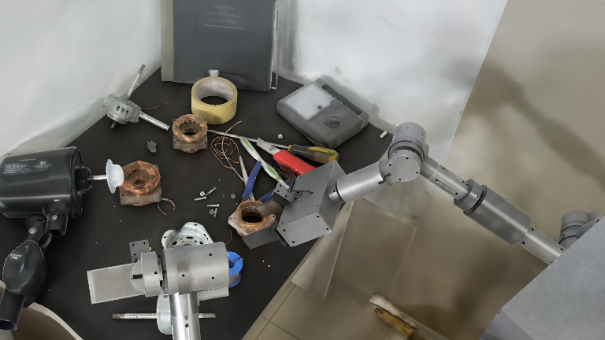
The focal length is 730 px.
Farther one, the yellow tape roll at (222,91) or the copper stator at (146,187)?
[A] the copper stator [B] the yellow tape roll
[B] the yellow tape roll
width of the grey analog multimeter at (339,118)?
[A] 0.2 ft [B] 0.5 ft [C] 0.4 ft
[B] 0.5 ft
